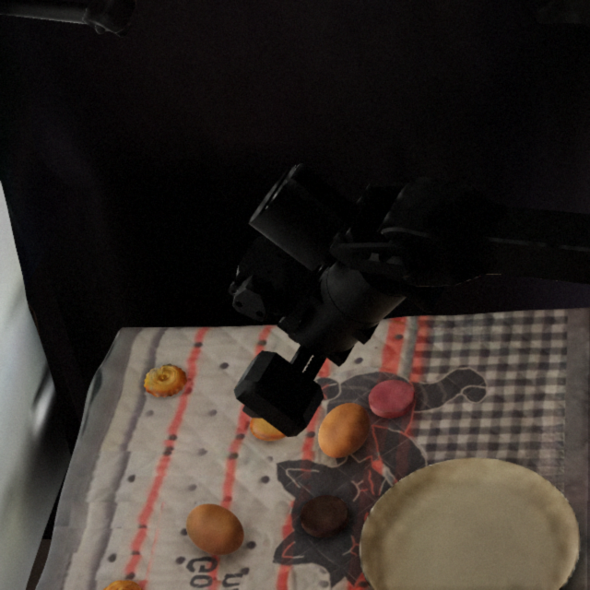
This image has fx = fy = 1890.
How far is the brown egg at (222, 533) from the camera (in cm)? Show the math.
True span ≈ 5.6 cm
Endpoints: (188, 516), (242, 543)
Apparent span = sqrt((242 - 188)^2 + (543 - 516)^2) = 60 px
Depth = focal length * true span / apparent span = 1890 * 5.6 / 60 = 176.4 cm
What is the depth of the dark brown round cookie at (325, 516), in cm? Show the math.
True span ≈ 4.6 cm
Endpoints: (299, 516), (349, 516)
Apparent span = 349 - 299 = 50 px
Depth = focal length * true span / apparent span = 1890 * 4.6 / 50 = 173.9 cm
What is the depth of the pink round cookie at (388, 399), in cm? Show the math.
True span ≈ 4.6 cm
Endpoints: (368, 399), (415, 399)
Apparent span = 415 - 368 = 47 px
Depth = focal length * true span / apparent span = 1890 * 4.6 / 47 = 185.0 cm
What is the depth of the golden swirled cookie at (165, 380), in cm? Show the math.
True span ≈ 4.3 cm
Endpoints: (144, 386), (186, 376)
Apparent span = sqrt((186 - 144)^2 + (386 - 376)^2) = 43 px
Depth = focal length * true span / apparent span = 1890 * 4.3 / 43 = 189.0 cm
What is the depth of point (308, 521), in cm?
173.6
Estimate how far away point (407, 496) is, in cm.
173.5
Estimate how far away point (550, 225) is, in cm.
133.3
